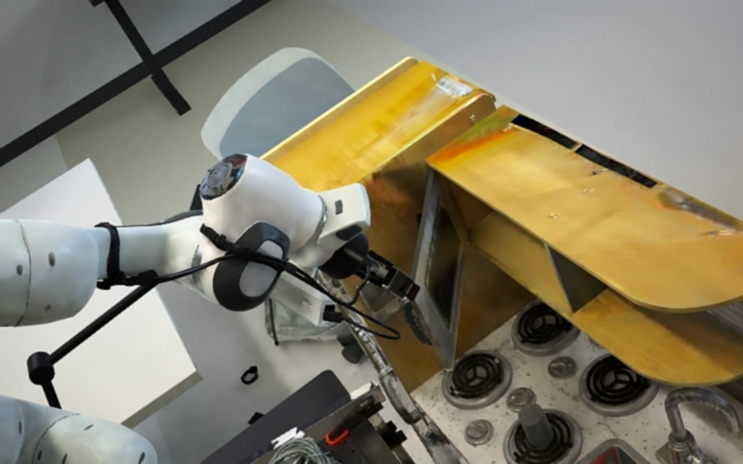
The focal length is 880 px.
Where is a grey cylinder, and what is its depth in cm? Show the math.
Location: (543, 429)
Opposite edges: (526, 405), (545, 445)
Size in pixels = √((545 - 526)² + (445 - 405)²) = 44 px
Physical size ≈ 7.3 cm
Depth = focal length × physical size / size in pixels = 880 × 7.3 / 44 = 146.0 cm
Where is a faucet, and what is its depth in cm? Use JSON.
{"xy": [675, 396], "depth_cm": 122.0}
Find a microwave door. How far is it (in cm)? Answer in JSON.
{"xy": [447, 267], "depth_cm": 142.5}
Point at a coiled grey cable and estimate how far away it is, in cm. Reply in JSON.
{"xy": [317, 453], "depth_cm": 141.1}
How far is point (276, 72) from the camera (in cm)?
230.8
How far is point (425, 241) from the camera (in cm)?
135.3
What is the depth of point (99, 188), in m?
2.53
